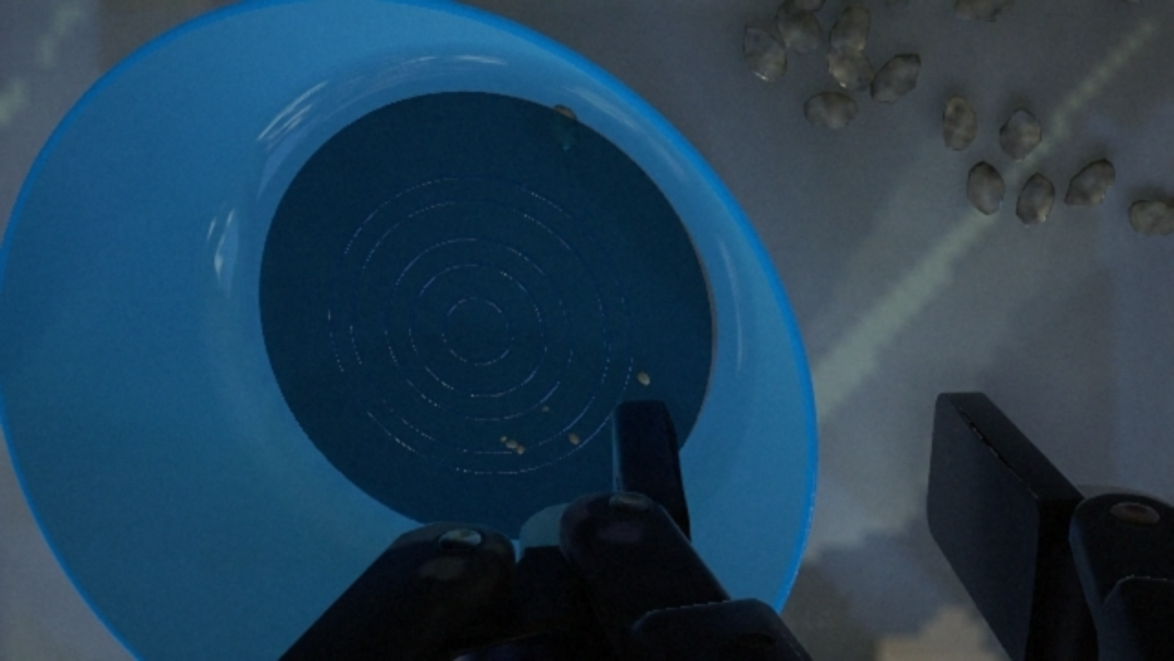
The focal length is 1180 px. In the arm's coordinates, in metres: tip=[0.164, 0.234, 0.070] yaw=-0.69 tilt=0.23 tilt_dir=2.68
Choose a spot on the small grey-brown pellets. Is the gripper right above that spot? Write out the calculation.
Small grey-brown pellets: pixel (855, 74)
Spot straight below the gripper: (802, 378)
Error right in the picture ≈ 0.005 m
Error up in the picture ≈ 0.050 m
Picture right, in the arm's axes = (cos(yaw), sin(yaw)) = (cos(-0.69), sin(-0.69)) = (0.771, -0.637)
Picture up, in the arm's axes = (-sin(yaw), cos(yaw)) = (0.637, 0.771)
Move = error right * picture right + error up * picture up = 0.005 * (0.771, -0.637) + 0.050 * (0.637, 0.771) = (0.036, 0.035) m
Target = tip + move = (0.164, 0.234) + (0.036, 0.035) = (0.200, 0.269) m
Length of the move = sqrt(0.036^2 + 0.035^2) = 0.050 m
Lined up (within 0.02 m)? 0.050 >= 0.02, so no
